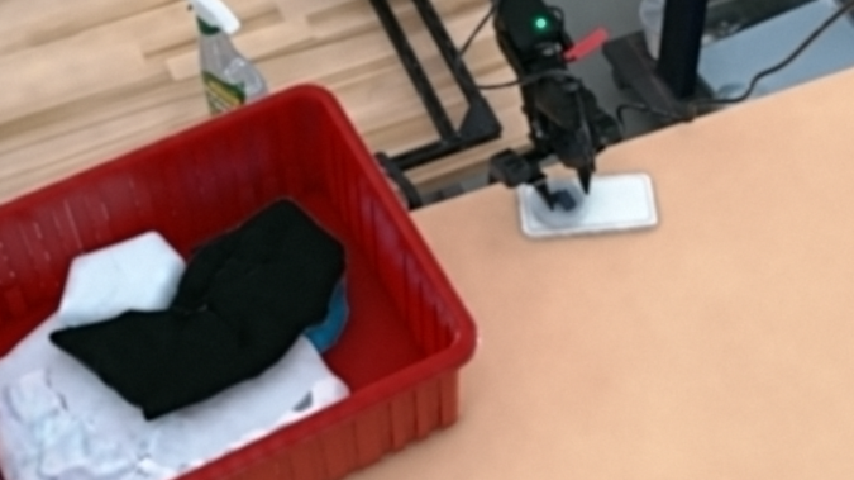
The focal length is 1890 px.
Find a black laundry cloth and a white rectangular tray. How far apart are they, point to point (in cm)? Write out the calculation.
Black laundry cloth: at (278, 270), depth: about 230.5 cm
White rectangular tray: at (624, 213), depth: about 252.0 cm
Offset in the image plane: about 41.9 cm
Depth offset = 252.0 - 230.5 = 21.5 cm
Straight-line distance = sqrt(offset in the image plane^2 + depth offset^2) = sqrt(41.9^2 + 21.5^2) = 47.1 cm
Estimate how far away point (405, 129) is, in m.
2.628
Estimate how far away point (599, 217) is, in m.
2.513
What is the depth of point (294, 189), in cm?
247.7
